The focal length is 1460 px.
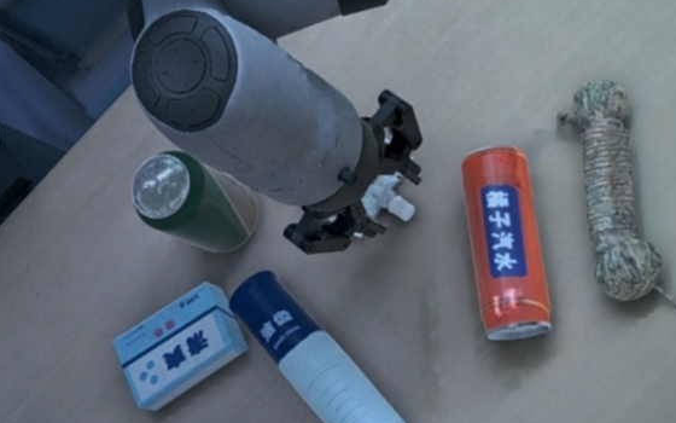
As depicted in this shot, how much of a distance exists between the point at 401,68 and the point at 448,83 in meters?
0.046

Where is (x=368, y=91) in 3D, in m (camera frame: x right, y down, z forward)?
(0.026, -0.101, 1.234)

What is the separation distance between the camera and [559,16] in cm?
118.0

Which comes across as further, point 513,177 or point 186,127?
point 513,177

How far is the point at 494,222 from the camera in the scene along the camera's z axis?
110.8cm

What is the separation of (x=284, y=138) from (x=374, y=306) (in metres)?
0.319

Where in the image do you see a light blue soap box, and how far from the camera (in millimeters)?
(155, 349), 1227 millimeters

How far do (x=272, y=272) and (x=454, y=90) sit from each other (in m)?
0.212

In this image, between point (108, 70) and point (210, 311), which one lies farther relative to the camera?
point (108, 70)

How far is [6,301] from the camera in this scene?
1.333 meters

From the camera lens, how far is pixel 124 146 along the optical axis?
131.9cm

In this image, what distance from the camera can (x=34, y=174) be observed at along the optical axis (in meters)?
1.429

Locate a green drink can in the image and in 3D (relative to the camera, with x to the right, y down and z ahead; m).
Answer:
(210, 218), at (-0.102, 0.005, 1.177)

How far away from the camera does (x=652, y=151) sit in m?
1.125

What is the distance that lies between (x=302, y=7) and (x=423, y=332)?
1.159ft

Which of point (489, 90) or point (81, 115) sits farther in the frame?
point (81, 115)

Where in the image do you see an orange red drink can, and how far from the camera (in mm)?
(518, 316), 1088 mm

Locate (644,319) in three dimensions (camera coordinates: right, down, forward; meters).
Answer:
(0.231, 0.082, 1.100)

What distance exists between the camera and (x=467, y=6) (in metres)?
1.214

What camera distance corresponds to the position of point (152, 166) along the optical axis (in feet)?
3.837
